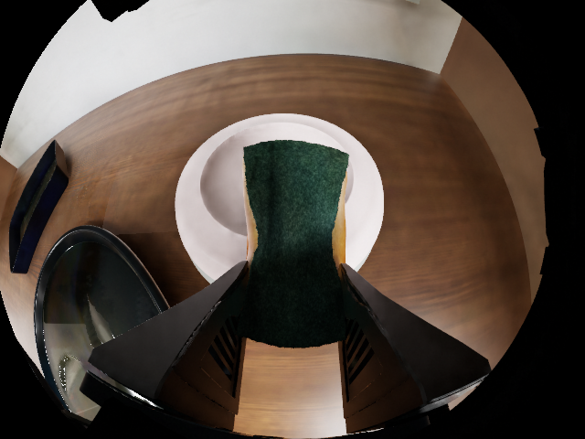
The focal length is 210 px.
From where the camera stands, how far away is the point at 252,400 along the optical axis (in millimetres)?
128

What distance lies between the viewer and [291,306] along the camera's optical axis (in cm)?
7.8

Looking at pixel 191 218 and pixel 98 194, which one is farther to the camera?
pixel 98 194

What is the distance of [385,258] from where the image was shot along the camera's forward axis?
16.9cm

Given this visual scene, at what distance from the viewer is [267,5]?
0.20 m

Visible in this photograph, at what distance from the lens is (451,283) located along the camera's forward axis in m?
0.16

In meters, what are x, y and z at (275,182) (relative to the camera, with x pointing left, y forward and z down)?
(0.007, 0.090, -0.016)

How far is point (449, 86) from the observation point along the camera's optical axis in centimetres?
27.6

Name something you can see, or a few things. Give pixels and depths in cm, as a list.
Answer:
- black rectangular tray (60, 181): 19.4 cm

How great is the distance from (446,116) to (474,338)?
1.032 feet

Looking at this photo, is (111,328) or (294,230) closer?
(294,230)

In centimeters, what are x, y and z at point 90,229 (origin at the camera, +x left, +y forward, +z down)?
(23.0, 15.7, 1.1)

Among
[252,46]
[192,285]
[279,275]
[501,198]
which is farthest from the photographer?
[252,46]

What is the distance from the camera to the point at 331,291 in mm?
81

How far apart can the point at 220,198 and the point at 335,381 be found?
174 millimetres

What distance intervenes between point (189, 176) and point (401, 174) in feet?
0.68

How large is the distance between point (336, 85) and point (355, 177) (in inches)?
7.60

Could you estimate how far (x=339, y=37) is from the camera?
10.19 inches
